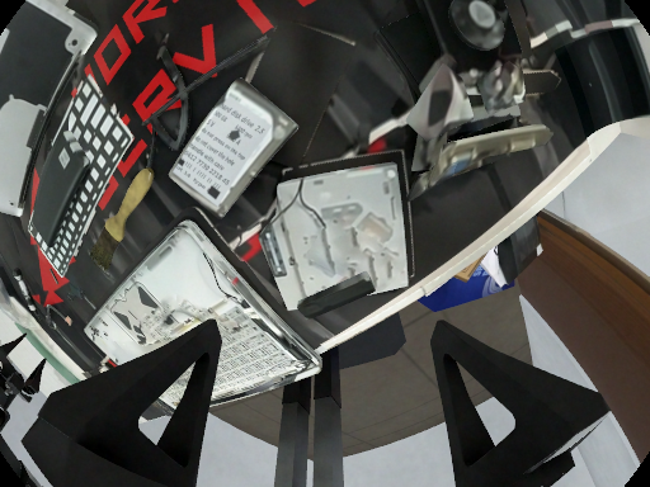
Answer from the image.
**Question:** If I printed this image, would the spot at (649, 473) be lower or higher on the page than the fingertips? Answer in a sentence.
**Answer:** In the image, the spot at (649, 473) appears lower than the fingertips.

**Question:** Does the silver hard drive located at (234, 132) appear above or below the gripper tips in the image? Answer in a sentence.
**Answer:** The silver hard drive located at (234, 132) appears above the gripper tips in the image.

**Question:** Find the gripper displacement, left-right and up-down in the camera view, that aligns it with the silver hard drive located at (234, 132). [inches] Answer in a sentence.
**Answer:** Lining up the fingers on the silver hard drive located at (234, 132) means moving them 3.0 inches to the left and 3.1 inches up.

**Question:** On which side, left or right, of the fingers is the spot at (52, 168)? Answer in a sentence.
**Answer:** With the gripper as reference, the spot at (52, 168) sits to the left.

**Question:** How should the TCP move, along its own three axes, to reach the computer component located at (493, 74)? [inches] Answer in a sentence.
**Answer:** The fingertips will meet the computer component located at (493, 74) after a gripper-frame move of 5.0 inches to the right, 5.3 inches up and 4.1 inches forward.

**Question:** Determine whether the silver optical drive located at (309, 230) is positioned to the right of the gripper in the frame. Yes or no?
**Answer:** no

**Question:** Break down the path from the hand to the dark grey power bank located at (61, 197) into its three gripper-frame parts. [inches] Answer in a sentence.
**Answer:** The fingertips will meet the dark grey power bank located at (61, 197) after a gripper-frame move of 12.6 inches to the left, 1.7 inches up and 5.2 inches forward.

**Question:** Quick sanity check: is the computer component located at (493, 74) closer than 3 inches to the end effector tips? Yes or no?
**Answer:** no

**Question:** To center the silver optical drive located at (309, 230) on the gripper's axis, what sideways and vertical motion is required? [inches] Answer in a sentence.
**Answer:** To line the gripper up with the silver optical drive located at (309, 230) in its own frame, it should move 0.6 inches to the left and 0.4 inches down.

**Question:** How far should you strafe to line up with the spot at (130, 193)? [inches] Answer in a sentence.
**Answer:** The TCP must translate sideways to align with the spot at (130, 193), by 7.7 inches to the left.

